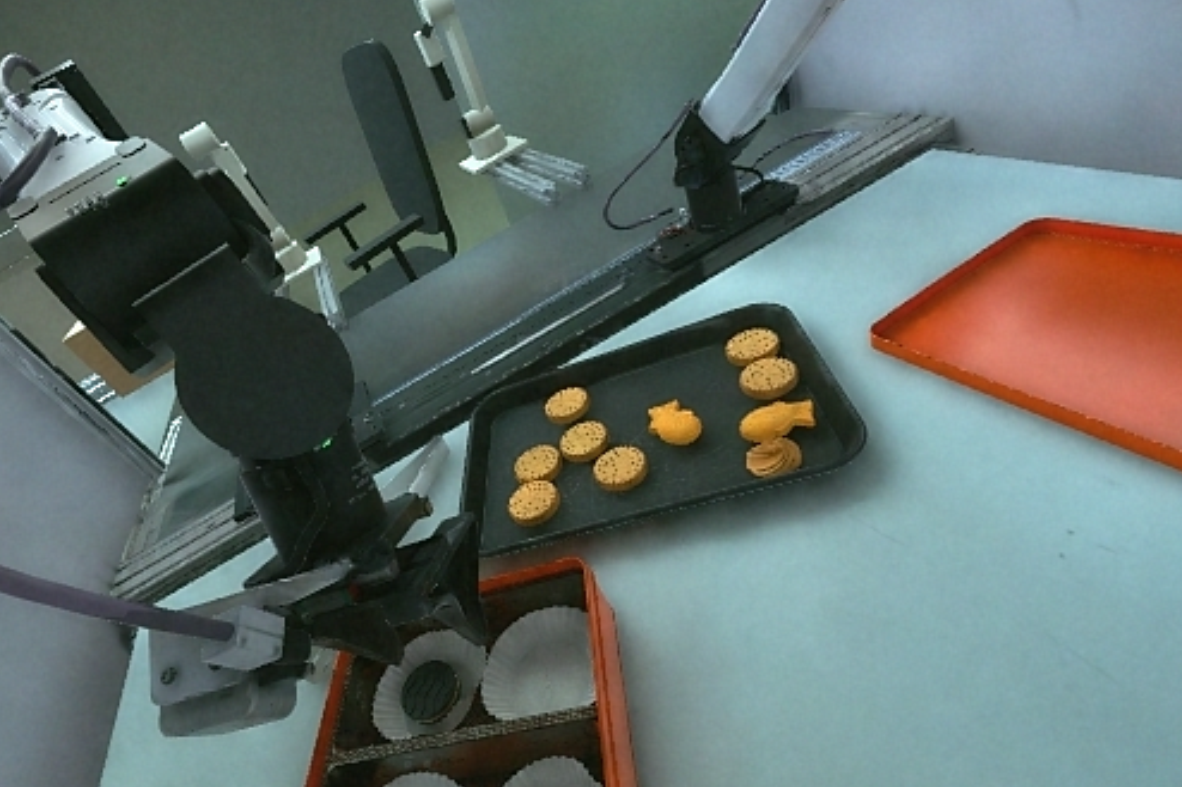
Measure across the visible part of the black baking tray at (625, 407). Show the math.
Real size ≈ 34.7 cm
Opposite edges: (464, 471), (836, 378)
Size in the image = √((836 - 464)² + (471 - 378)²) = 383 px
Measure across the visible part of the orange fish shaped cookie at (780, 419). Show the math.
Real size ≈ 6.0 cm
Opposite edges: (742, 432), (813, 408)
Size in the image = √((813 - 742)² + (432 - 408)²) = 75 px
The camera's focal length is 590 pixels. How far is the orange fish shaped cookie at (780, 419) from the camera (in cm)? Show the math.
Distance from the camera = focal length × real size / size in the image = 590 × 6.0 / 75 = 47.2 cm
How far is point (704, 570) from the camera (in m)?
0.438
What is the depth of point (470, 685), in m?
0.445
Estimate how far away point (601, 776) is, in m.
0.364
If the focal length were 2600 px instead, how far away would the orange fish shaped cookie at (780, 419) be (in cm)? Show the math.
Distance from the camera = focal length × real size / size in the image = 2600 × 6.0 / 75 = 208.0 cm
